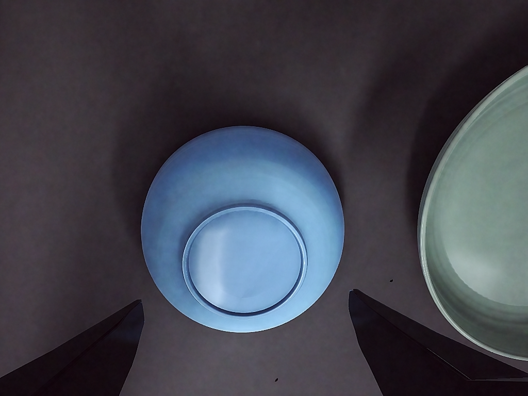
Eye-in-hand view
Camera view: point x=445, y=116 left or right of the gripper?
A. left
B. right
B
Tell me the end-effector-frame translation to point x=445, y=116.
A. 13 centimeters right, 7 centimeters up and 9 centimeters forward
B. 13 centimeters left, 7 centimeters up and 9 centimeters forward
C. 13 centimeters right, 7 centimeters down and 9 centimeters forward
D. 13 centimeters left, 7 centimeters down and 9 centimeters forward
A
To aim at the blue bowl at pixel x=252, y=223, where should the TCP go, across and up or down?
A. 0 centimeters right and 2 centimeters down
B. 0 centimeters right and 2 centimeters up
B
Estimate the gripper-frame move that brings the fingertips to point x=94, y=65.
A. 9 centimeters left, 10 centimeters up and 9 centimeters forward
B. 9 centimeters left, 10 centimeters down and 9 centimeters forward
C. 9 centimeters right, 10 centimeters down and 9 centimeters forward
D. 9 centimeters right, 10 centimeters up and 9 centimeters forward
A
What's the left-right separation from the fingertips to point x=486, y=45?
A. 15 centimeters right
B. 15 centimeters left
A
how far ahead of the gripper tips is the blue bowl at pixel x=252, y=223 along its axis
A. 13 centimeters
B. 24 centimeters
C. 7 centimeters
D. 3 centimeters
D
